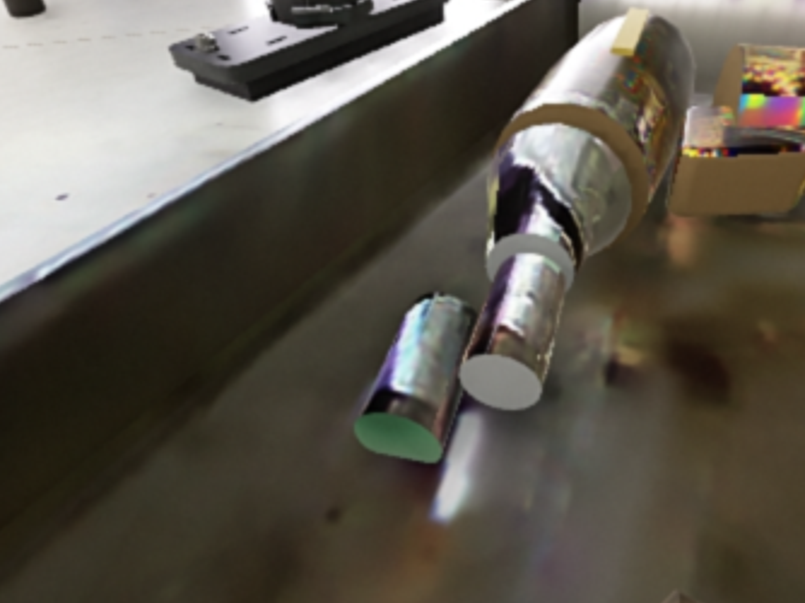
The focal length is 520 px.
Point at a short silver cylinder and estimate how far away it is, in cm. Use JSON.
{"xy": [408, 430], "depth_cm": 12.5}
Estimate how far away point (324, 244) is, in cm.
18.0
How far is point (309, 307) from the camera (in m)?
0.175
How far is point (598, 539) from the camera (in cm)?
11.9
